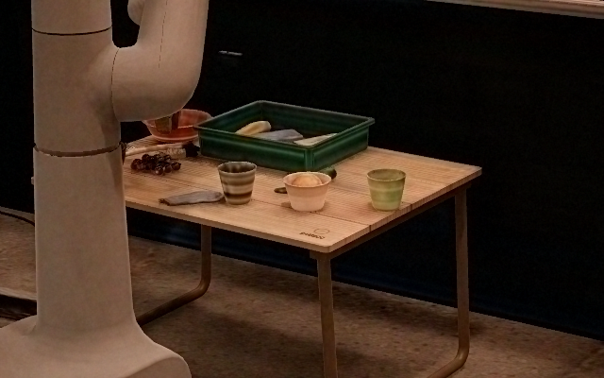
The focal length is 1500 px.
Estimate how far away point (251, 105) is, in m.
3.50
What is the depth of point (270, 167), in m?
3.25
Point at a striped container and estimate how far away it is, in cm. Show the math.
Pixel: (235, 186)
Endpoints: (220, 183), (253, 183)
Size in the image = 253 - 220 = 33 px
True size: about 6.6 cm
Distance from the camera = focal length * true size / size in the image = 1500 * 6.6 / 33 = 300.0 cm
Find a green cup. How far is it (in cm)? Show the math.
Pixel: (381, 188)
Endpoints: (369, 189), (403, 189)
Size in the image = 403 - 369 = 34 px
True size: about 6.8 cm
Distance from the camera = focal length * true size / size in the image = 1500 * 6.8 / 34 = 300.0 cm
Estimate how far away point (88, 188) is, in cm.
268.0
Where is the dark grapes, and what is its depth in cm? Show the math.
Pixel: (158, 164)
Endpoints: (130, 164), (180, 164)
Size in the image = 180 - 130 = 50 px
True size: about 11.1 cm
Distance from the camera = focal length * true size / size in the image = 1500 * 11.1 / 50 = 333.0 cm
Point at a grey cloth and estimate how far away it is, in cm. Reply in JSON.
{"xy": [214, 195], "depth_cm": 307.6}
